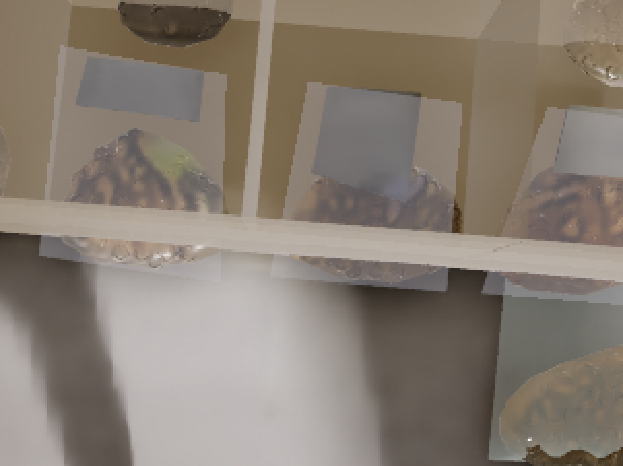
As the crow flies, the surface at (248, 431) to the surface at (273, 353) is 1.6 cm.
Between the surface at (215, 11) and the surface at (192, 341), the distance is 6.6 cm.
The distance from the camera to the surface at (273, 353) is 12.6 cm.
